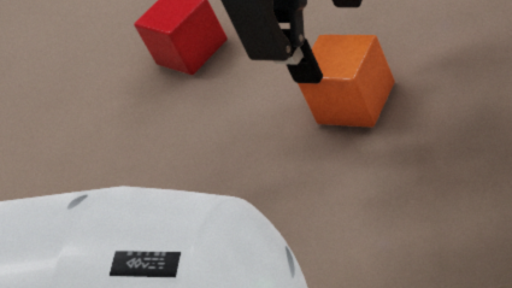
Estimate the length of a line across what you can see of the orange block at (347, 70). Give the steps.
Physical size ≈ 6.6 cm
Opposite edges: (344, 125), (349, 35)
Size in the image = √((349 − 344)² + (125 − 35)²) = 90 px
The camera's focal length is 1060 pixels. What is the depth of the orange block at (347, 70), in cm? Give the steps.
Depth = focal length × physical size ÷ size in the image = 1060 × 6.6 ÷ 90 = 77.7 cm
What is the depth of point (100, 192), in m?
0.38
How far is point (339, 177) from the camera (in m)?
0.74
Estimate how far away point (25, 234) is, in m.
0.36
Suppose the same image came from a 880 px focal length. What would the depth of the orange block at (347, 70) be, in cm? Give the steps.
Depth = focal length × physical size ÷ size in the image = 880 × 6.6 ÷ 90 = 64.5 cm
